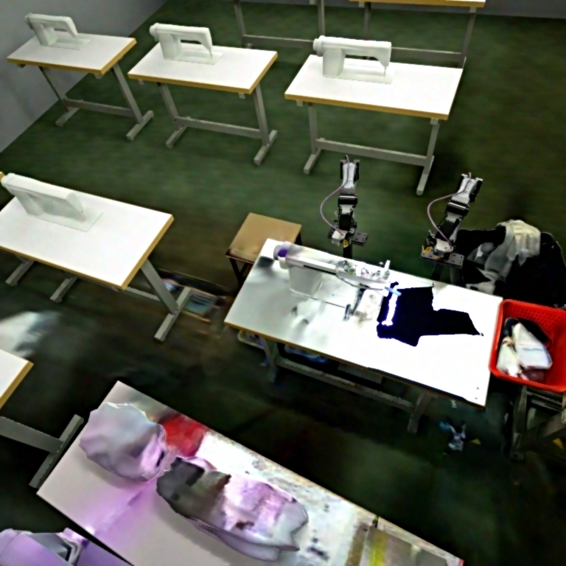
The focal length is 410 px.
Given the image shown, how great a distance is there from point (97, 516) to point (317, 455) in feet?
3.959

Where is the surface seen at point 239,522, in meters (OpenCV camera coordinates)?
(-0.155, 0.859, 1.466)

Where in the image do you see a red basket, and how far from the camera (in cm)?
[557, 371], 174.5 cm

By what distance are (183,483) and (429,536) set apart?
4.482 ft

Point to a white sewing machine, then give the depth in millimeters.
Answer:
(301, 272), 1977 millimeters

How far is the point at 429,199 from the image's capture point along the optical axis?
337.0cm

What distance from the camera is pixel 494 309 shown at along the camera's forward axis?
1918 mm

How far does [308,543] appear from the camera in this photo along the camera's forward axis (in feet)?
4.972

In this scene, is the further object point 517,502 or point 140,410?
point 517,502

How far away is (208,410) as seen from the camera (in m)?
2.621

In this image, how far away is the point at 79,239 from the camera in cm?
251.3

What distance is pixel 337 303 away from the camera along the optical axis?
2.042 meters

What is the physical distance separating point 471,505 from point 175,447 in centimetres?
158.7

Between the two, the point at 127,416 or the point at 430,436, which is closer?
the point at 127,416

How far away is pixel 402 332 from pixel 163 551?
4.382 ft

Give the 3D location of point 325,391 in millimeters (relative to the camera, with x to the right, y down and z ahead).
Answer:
(269, 691, 2595)

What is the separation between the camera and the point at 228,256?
8.909 feet

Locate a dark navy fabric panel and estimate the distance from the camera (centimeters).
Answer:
(407, 322), 193.6 centimeters

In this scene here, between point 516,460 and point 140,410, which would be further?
point 516,460

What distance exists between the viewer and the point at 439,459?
230.2 cm
